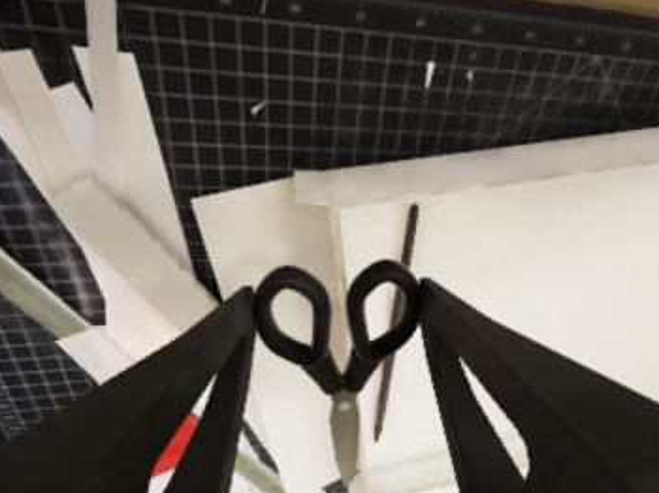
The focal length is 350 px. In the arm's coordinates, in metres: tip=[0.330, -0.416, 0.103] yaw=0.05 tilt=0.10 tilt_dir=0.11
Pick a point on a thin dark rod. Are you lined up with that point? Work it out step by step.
Thin dark rod: pixel (386, 388)
Going straight down, the gripper lands at: (321, 207)
Error right in the image ≈ 0.036 m
Error up in the image ≈ -0.133 m
Image right, in the arm's axes = (cos(yaw), sin(yaw)) = (cos(0.05), sin(0.05)) = (0.999, 0.050)
Image up, in the arm's axes = (-sin(yaw), cos(yaw)) = (-0.050, 0.999)
Move = error right × image right + error up × image up = 0.036 × (0.999, 0.050) + (-0.133) × (-0.050, 0.999) = (0.043, -0.131) m
New position = tip + move = (0.330, -0.416) + (0.043, -0.131) = (0.373, -0.547) m
Length of the move = √(0.043² + (-0.131)²) = 0.138 m
Lined up (within 0.02 m)? 0.138 ≥ 0.02, so no
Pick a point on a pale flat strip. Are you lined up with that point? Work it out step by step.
Pale flat strip: pixel (80, 209)
Going straight down, the gripper lands at: (321, 207)
Error right in the image ≈ -0.102 m
Error up in the image ≈ 0.010 m
Image right, in the arm's axes = (cos(yaw), sin(yaw)) = (cos(0.05), sin(0.05)) = (0.999, 0.050)
Image up, in the arm's axes = (-sin(yaw), cos(yaw)) = (-0.050, 0.999)
Move = error right × image right + error up × image up = -0.102 × (0.999, 0.050) + 0.010 × (-0.050, 0.999) = (-0.102, 0.005) m
New position = tip + move = (0.330, -0.416) + (-0.102, 0.005) = (0.228, -0.411) m
Length of the move = √((-0.102)² + 0.005²) = 0.102 m
Lined up (within 0.02 m)? 0.102 ≥ 0.02, so no
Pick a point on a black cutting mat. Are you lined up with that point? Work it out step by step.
Black cutting mat: pixel (418, 89)
Going straight down, the gripper lands at: (321, 207)
Error right in the image ≈ 0.046 m
Error up in the image ≈ 0.054 m
Image right, in the arm's axes = (cos(yaw), sin(yaw)) = (cos(0.05), sin(0.05)) = (0.999, 0.050)
Image up, in the arm's axes = (-sin(yaw), cos(yaw)) = (-0.050, 0.999)
Move = error right × image right + error up × image up = 0.046 × (0.999, 0.050) + 0.054 × (-0.050, 0.999) = (0.043, 0.056) m
New position = tip + move = (0.330, -0.416) + (0.043, 0.056) = (0.373, -0.360) m
Length of the move = √(0.043² + 0.056²) = 0.071 m
Lined up (within 0.02 m)? 0.071 ≥ 0.02, so no
